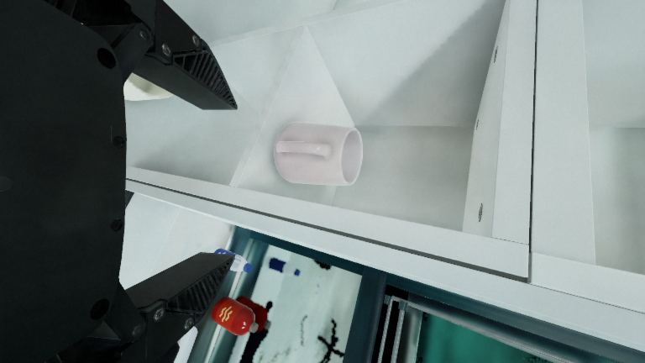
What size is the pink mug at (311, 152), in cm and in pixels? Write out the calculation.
Actual size: about 12.0 cm
Edge pixels: (273, 150), (362, 156)
Size in the image = sqrt((362 - 273)^2 + (156 - 150)^2) = 89 px
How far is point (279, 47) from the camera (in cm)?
38.4
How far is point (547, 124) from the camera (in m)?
0.16
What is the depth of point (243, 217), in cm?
23.9
